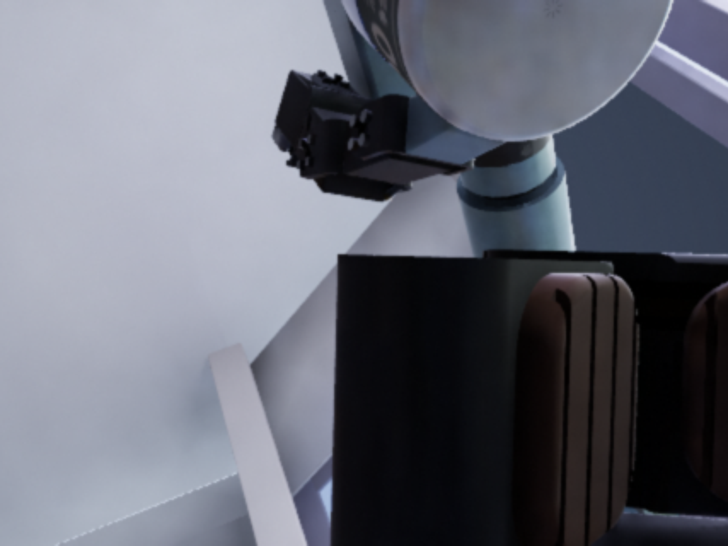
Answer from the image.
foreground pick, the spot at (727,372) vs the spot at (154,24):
The spot at (727,372).
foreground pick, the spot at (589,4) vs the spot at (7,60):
The spot at (589,4).
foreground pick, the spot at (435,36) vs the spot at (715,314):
The spot at (715,314).
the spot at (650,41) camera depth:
7.0 inches.
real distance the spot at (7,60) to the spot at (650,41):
69.8 inches.
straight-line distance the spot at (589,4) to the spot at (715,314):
4.8 inches.
